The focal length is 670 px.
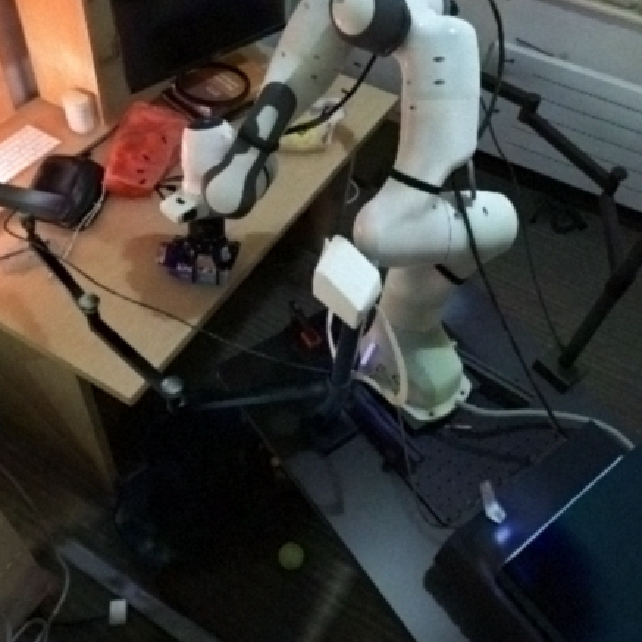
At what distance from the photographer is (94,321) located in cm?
114.5

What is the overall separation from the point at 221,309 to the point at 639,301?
1578 millimetres

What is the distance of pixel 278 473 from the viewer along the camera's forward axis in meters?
1.943

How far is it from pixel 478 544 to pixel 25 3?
4.994 ft

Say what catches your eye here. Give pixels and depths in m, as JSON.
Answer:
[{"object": "long pale roll", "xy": [625, 0], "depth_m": 2.363}]

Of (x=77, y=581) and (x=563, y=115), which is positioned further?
(x=563, y=115)

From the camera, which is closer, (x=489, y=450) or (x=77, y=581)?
(x=489, y=450)

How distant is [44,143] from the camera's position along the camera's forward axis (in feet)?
5.365

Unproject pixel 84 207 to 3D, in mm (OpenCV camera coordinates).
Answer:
(-536, -256, 1491)

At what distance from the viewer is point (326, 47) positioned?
1005 mm

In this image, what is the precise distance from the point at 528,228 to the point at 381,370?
1787mm

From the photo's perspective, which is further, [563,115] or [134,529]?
[563,115]

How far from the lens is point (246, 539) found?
1.764 metres

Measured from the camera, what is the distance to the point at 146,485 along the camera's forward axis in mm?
1765

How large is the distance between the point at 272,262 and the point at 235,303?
244mm

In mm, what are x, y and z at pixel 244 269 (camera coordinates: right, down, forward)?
(-171, -114, 1477)

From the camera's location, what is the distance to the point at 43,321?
1337 mm

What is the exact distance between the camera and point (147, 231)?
152.0cm
